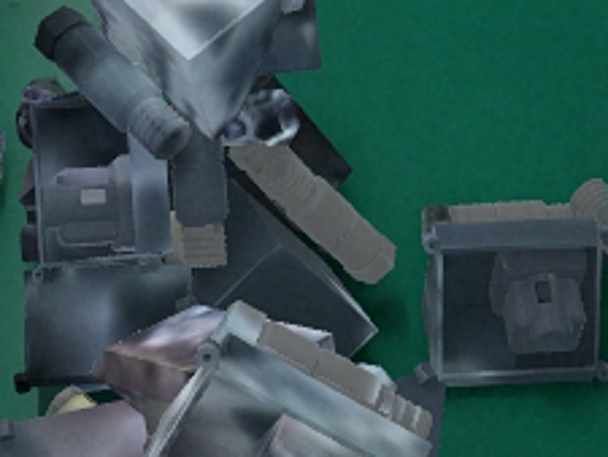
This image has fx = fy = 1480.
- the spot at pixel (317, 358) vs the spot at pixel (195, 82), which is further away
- The spot at pixel (195, 82)
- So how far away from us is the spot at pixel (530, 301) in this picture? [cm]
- 77.7 centimeters
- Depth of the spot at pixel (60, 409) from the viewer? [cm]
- 69.4 centimeters
